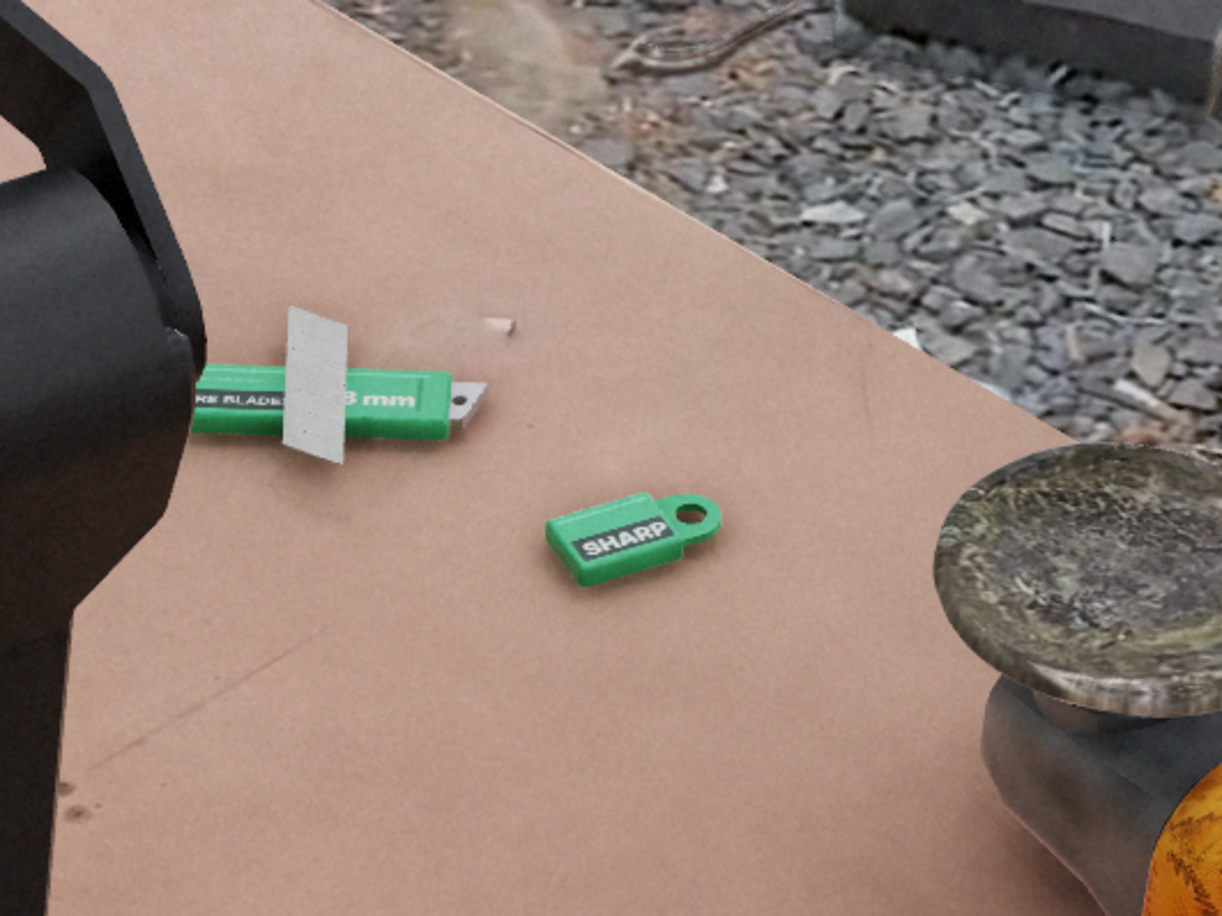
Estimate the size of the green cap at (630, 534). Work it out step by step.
Physical size ≈ 5.2 cm
Edges: (556, 556), (719, 508)
Size in pixels = √((719 − 556)² + (556 − 508)²) = 170 px
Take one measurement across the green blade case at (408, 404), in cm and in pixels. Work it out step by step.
Physical size ≈ 4.1 cm
Edges: (345, 402), (480, 407)
Size in pixels = √((480 − 345)² + (407 − 402)²) = 135 px
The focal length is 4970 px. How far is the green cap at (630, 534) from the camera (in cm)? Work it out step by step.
Depth = focal length × physical size / size in pixels = 4970 × 5.2 / 170 = 152.0 cm
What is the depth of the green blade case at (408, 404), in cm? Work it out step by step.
Depth = focal length × physical size / size in pixels = 4970 × 4.1 / 135 = 150.9 cm
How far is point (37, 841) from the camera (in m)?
0.988
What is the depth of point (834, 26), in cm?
263.4
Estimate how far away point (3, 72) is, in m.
0.906
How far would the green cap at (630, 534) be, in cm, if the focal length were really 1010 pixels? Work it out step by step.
Depth = focal length × physical size / size in pixels = 1010 × 5.2 / 170 = 30.9 cm
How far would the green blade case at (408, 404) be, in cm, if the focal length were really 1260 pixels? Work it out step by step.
Depth = focal length × physical size / size in pixels = 1260 × 4.1 / 135 = 38.3 cm
